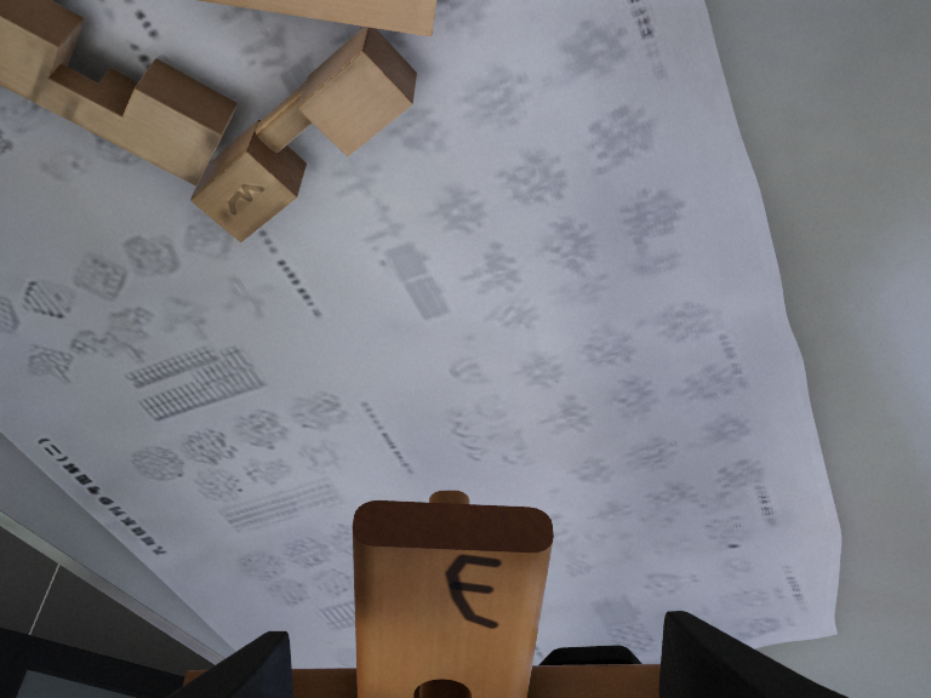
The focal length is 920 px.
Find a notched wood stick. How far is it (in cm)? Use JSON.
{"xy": [407, 628], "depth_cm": 13.6}
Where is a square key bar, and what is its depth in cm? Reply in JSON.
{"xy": [372, 79], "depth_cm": 24.0}
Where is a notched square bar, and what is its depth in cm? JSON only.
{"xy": [163, 99], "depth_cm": 24.6}
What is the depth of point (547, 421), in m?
0.350
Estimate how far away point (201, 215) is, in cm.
29.2
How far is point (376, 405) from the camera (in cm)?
34.6
